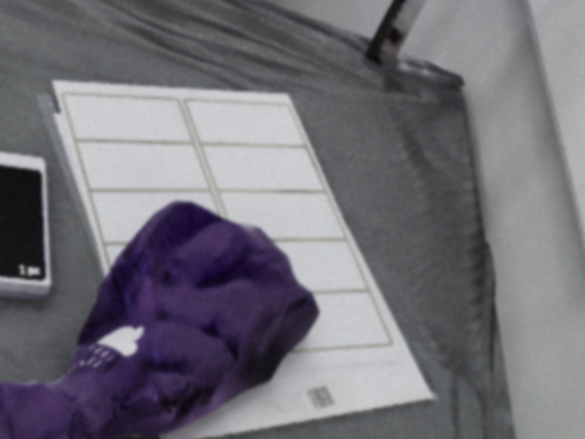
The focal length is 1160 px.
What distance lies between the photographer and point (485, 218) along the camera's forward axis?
103.1 cm

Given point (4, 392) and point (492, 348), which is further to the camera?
point (492, 348)

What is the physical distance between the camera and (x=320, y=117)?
3.406ft

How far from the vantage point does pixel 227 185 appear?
929 mm

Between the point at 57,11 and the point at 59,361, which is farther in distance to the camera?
the point at 57,11

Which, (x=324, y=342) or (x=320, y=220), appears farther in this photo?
(x=320, y=220)

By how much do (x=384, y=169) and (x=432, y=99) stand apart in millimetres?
129

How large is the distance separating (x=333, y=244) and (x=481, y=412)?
0.567 ft

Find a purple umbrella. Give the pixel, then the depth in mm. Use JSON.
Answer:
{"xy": [139, 366], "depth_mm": 719}

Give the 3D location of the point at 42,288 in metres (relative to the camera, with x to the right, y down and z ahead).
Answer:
(-0.167, 0.046, 0.781)

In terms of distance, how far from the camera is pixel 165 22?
1036 millimetres

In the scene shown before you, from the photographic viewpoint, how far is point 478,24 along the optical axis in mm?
1163

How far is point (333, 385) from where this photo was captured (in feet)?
2.767

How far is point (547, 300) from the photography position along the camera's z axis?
2.932 feet

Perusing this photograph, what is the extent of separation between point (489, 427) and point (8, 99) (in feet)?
1.454

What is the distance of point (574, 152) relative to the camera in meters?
0.908

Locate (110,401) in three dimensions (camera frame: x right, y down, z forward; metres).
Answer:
(-0.110, 0.110, 0.712)

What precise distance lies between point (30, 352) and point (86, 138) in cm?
20.4
